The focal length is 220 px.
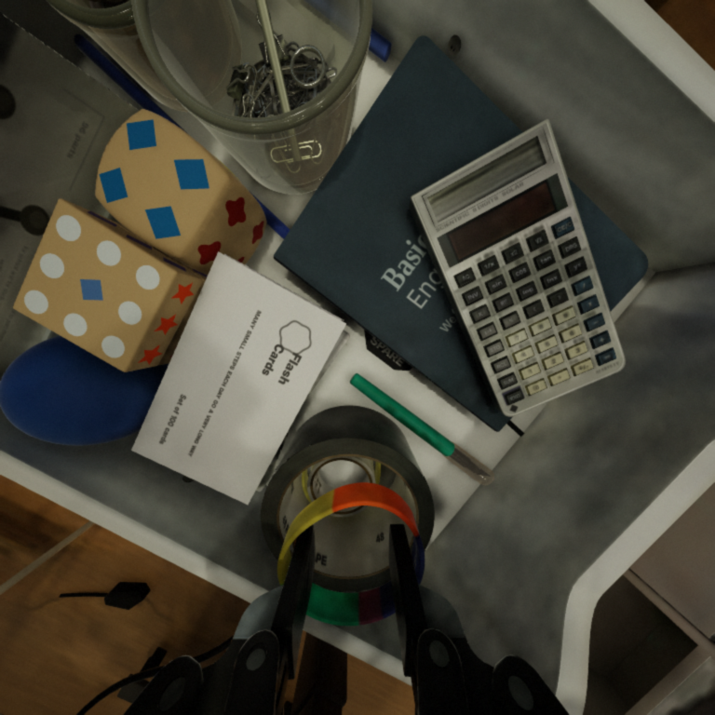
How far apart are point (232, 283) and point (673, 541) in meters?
1.179

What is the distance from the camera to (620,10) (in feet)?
0.269

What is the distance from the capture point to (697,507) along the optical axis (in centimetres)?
59.1

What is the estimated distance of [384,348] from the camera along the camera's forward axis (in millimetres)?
157

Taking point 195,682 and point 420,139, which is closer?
point 195,682

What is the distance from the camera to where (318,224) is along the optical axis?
0.400 ft

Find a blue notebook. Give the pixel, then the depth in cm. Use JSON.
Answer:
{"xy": [378, 166], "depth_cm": 11.7}

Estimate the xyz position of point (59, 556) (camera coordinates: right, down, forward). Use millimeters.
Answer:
(-1041, 693, 759)

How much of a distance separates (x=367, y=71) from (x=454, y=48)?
2.04 inches

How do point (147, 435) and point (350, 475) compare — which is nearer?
point (147, 435)

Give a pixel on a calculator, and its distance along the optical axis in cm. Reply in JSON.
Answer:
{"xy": [531, 317], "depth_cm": 11.7}

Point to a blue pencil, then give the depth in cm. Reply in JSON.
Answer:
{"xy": [142, 99], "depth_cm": 12.9}

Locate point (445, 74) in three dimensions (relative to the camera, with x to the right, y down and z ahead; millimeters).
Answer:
(45, -144, 110)

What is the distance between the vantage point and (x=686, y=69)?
0.085 m

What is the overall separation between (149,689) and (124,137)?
187 millimetres

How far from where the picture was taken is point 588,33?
8.7 centimetres

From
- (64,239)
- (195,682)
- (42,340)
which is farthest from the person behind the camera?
(42,340)

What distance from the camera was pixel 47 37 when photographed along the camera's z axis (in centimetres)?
13.0

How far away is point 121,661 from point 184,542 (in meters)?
1.500

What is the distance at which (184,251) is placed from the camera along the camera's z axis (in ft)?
0.336

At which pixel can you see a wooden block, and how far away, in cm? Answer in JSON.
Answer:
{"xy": [139, 161], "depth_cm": 9.2}
